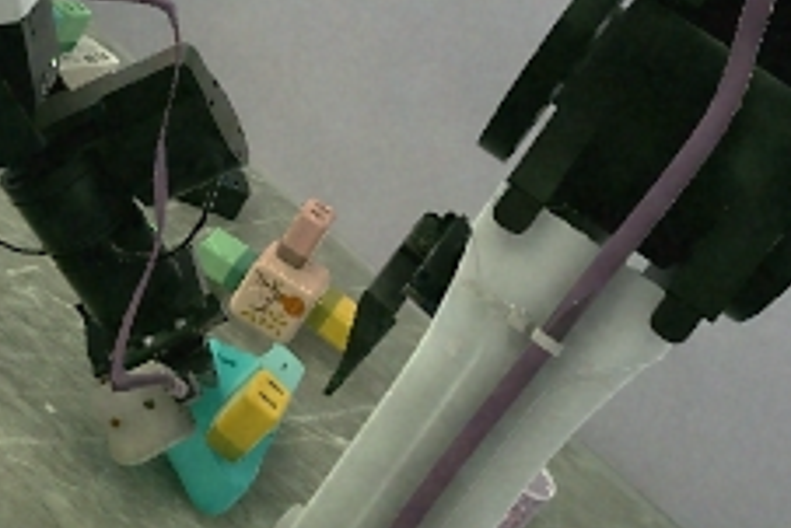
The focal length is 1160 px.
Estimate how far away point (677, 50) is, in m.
0.31
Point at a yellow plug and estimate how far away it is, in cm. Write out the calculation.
Location: (229, 431)
Edge pixels: (214, 450), (279, 385)
Span in pixels = sqrt((279 - 214)^2 + (450 - 385)^2) = 92 px
Real span: about 5.6 cm
Depth = focal length * real span / span in pixels = 1160 * 5.6 / 92 = 70.6 cm
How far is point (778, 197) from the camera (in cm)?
29.8
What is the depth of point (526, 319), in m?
0.31
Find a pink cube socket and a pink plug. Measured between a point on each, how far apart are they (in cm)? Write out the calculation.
Pink cube socket: pixel (274, 316), depth: about 91.5 cm
Pink plug: pixel (313, 218), depth: about 90.1 cm
Offset across the image: about 8.3 cm
Depth offset = 91.5 - 90.1 = 1.4 cm
Total distance = sqrt(offset across the image^2 + depth offset^2) = sqrt(8.3^2 + 1.4^2) = 8.4 cm
